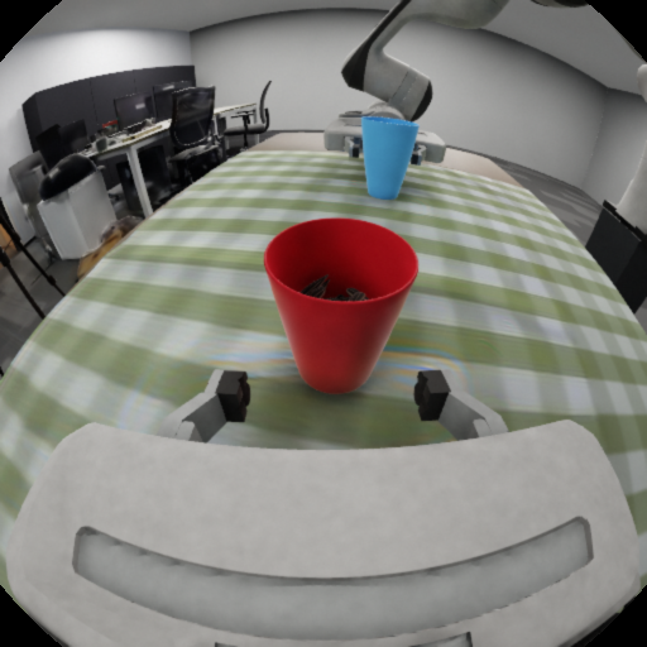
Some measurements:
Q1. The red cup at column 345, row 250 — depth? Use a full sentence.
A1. The distance between the camera and the red cup at column 345, row 250 comes out to 153mm.

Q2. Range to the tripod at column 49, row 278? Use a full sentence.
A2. In this image, the depth of the tripod at column 49, row 278 is roughly 825mm.

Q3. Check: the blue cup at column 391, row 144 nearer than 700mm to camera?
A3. yes

